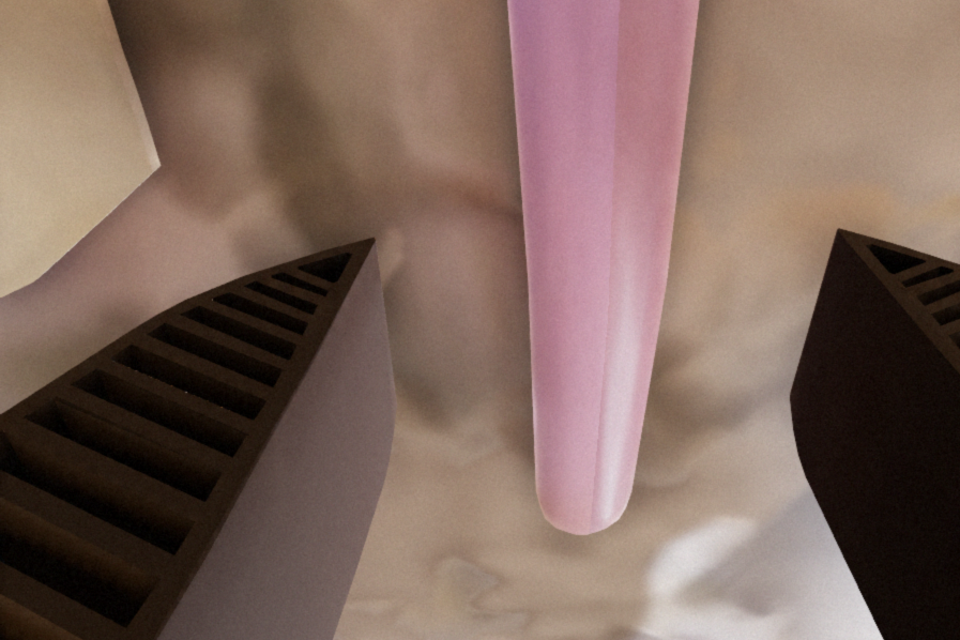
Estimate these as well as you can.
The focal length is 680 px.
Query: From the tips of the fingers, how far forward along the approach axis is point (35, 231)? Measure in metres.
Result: Roughly 0.009m.
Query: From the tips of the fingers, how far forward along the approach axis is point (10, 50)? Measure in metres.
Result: Roughly 0.009m.
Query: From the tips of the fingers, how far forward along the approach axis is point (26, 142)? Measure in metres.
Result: Roughly 0.010m.
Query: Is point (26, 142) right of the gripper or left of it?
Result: Should be left.
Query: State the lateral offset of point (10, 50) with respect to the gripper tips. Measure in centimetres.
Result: 6.1cm to the left, approximately.
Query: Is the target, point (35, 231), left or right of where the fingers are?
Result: That's left.
